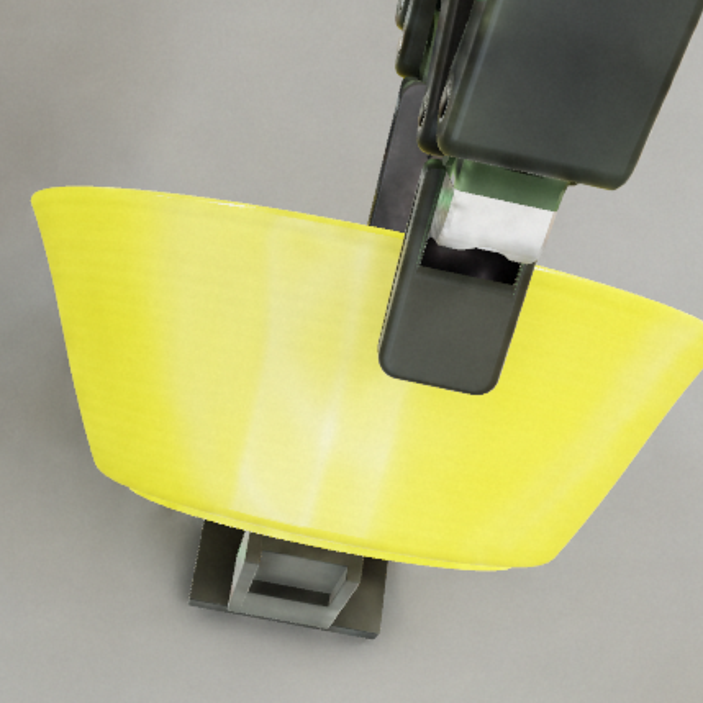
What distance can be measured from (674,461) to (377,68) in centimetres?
17.9

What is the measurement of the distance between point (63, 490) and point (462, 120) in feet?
0.781

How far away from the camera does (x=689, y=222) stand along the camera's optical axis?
461 mm

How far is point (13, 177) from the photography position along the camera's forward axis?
1.369 ft

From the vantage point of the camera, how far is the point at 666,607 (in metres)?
0.391

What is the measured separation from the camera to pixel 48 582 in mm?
358

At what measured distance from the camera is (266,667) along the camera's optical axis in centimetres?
35.9

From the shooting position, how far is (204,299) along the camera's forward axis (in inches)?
9.90

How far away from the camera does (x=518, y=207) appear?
0.626 ft

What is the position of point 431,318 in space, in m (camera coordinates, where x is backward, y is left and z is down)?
(-0.211, -0.014, -0.005)

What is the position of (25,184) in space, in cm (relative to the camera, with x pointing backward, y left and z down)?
(-41.7, 10.9, -5.5)

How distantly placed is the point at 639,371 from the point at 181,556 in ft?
0.535

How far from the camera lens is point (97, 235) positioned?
265mm
